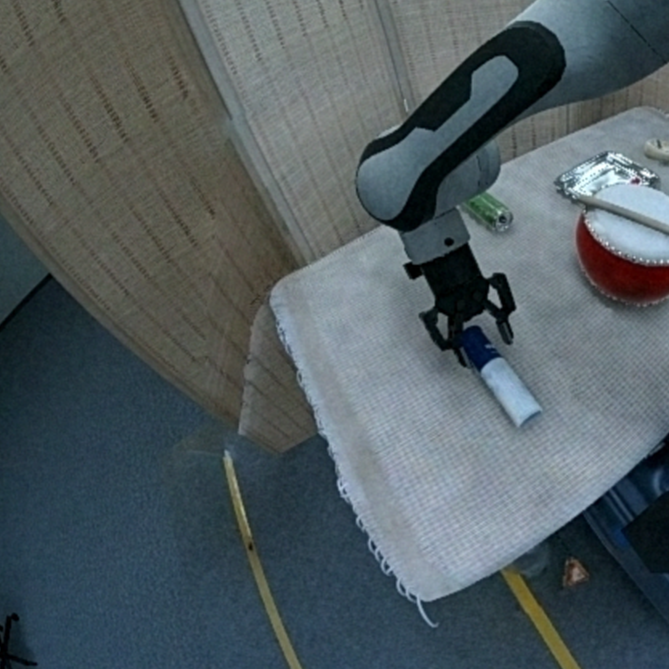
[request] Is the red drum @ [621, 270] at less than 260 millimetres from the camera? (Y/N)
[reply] N
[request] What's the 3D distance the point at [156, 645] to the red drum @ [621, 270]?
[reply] I'd say 2048 millimetres.
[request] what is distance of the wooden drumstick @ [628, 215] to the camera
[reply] The depth is 452 millimetres.
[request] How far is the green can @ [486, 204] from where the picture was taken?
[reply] It's 704 millimetres away.
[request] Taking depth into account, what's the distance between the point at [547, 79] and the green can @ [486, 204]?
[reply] roughly 555 millimetres
